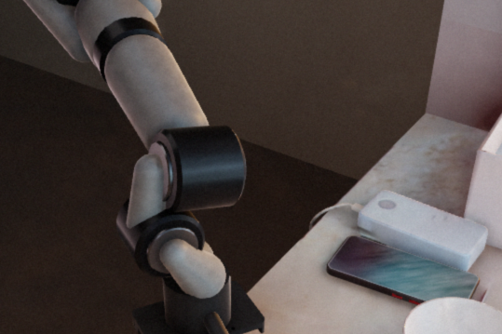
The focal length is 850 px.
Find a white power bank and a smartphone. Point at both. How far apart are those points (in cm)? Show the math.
White power bank: pixel (458, 245), depth ≈ 99.3 cm
Smartphone: pixel (415, 273), depth ≈ 97.7 cm
Difference in the image plane ≈ 6.2 cm
Depth difference = 99.3 − 97.7 = 1.6 cm
Distance = √(difference in the image plane² + depth difference²) = √(6.2² + 1.6²) = 6.4 cm
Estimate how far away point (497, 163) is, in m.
0.982
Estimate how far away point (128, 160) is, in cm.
254.5
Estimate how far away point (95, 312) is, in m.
2.007
